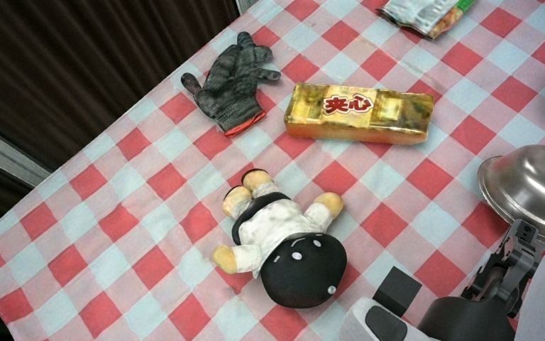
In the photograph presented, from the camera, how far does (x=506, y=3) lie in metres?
0.614

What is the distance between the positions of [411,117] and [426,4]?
196mm

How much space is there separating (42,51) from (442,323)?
2.047ft

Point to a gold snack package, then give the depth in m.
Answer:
[414,114], 0.519 m

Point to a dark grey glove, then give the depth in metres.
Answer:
(233, 114), 0.594 metres

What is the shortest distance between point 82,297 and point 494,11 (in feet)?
2.171

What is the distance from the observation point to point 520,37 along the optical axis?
589 mm

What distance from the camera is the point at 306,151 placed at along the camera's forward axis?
0.571 m

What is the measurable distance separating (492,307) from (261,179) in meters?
0.277

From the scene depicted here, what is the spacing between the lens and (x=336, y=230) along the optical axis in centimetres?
52.3

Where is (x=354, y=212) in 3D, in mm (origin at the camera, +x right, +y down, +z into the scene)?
(98, 51, 528)

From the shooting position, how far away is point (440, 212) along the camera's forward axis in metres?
0.513

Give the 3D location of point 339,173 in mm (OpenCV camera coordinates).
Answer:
(84, 4, 551)

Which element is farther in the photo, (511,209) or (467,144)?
(467,144)

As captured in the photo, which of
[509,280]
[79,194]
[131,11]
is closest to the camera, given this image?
[509,280]

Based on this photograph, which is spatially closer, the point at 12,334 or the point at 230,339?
the point at 230,339

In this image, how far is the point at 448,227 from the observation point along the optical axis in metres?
0.504

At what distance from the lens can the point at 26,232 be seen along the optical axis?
0.586 meters

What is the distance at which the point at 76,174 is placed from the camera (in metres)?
0.611
